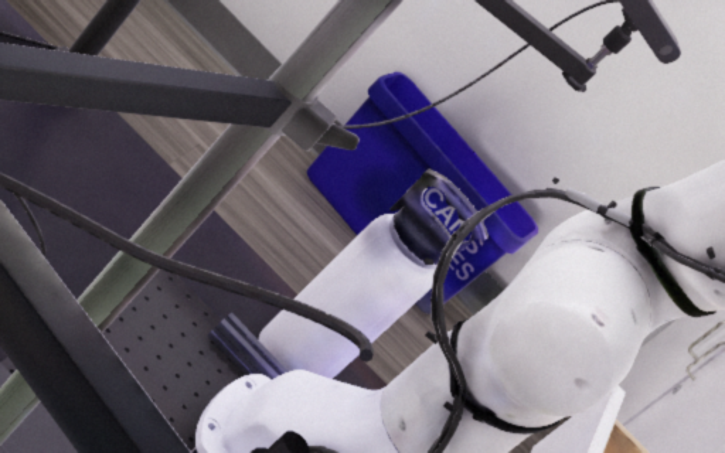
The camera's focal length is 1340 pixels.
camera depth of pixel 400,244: 130 centimetres.
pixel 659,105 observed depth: 299 centimetres.
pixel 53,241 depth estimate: 131 centimetres.
